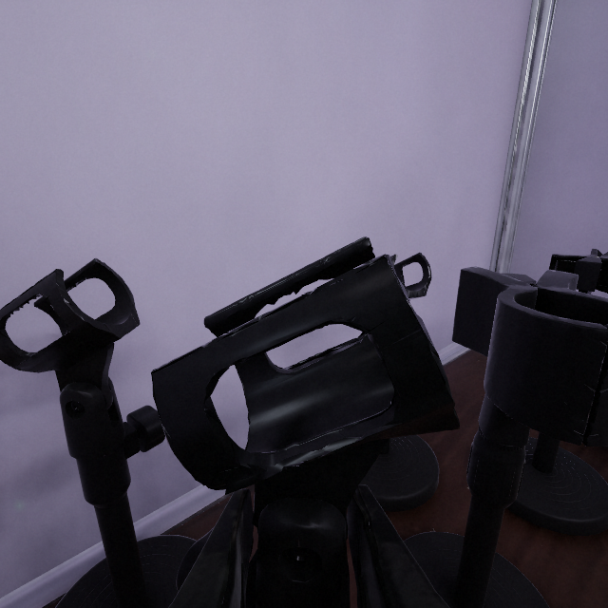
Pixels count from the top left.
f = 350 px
* **depth of the spot at (407, 333) (centimetres):** 4.8
* **depth of the spot at (357, 542) (centimetres):** 8.0
* **depth of the spot at (85, 528) (centimetres):** 28.1
* **depth of the spot at (366, 380) (centimetres):** 7.9
* **depth of the spot at (295, 234) (centimetres):** 35.4
